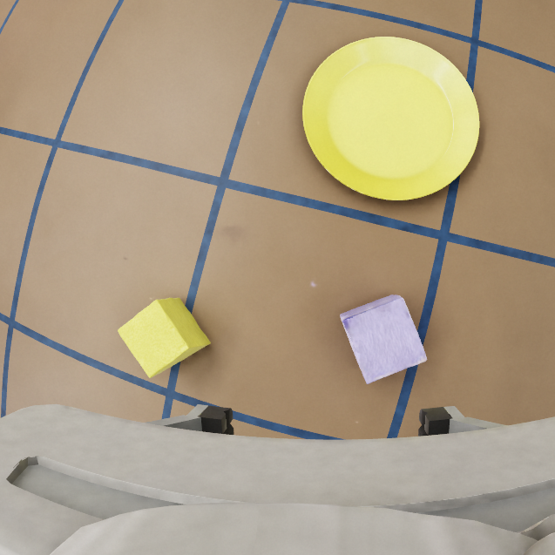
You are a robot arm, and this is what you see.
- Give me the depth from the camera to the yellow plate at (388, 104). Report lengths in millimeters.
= 376
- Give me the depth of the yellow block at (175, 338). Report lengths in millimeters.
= 349
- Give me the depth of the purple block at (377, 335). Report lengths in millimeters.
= 324
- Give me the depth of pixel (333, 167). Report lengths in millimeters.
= 372
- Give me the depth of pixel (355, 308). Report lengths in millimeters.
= 377
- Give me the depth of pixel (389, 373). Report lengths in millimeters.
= 323
